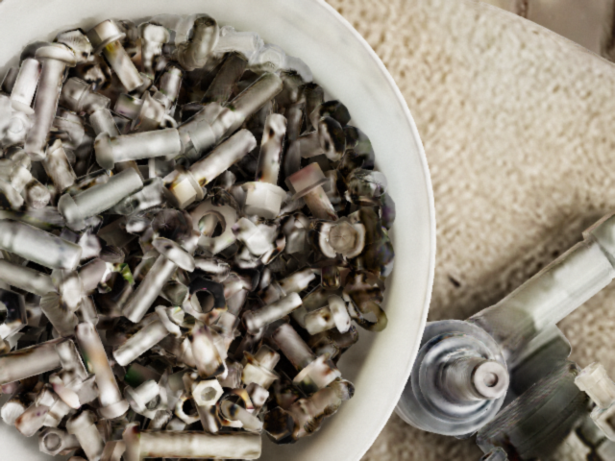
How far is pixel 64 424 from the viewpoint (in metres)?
0.35

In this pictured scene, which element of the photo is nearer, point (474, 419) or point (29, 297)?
point (29, 297)

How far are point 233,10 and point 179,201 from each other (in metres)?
0.06

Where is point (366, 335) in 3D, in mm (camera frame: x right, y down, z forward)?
(18, 32, 385)

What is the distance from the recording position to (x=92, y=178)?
0.35 m

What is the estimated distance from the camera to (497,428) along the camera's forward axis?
1.305 ft

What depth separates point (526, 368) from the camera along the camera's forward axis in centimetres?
41.1

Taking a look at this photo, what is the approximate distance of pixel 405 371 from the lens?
0.33 m

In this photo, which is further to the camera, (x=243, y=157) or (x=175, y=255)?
(x=243, y=157)

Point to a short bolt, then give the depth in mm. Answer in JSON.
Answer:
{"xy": [332, 317], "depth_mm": 361}

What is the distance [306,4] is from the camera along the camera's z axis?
344mm

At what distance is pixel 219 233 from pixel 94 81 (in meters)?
0.06

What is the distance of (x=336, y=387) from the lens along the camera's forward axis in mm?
355

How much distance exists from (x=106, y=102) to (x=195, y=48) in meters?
0.04

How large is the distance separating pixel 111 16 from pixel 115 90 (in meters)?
0.02

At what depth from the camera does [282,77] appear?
394 mm

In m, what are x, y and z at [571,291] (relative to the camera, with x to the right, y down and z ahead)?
(0.084, 0.019, 0.408)
